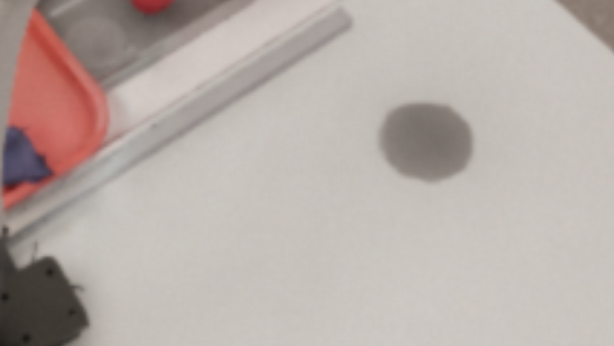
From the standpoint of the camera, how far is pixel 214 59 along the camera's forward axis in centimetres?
108.2

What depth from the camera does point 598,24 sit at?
2028 millimetres

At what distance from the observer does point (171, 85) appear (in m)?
1.067

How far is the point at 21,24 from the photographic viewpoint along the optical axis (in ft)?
2.468

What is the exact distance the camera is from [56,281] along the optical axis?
0.944 metres

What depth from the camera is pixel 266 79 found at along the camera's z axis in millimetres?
1069

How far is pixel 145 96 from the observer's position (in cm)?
106.0

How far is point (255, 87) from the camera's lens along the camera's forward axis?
41.93 inches
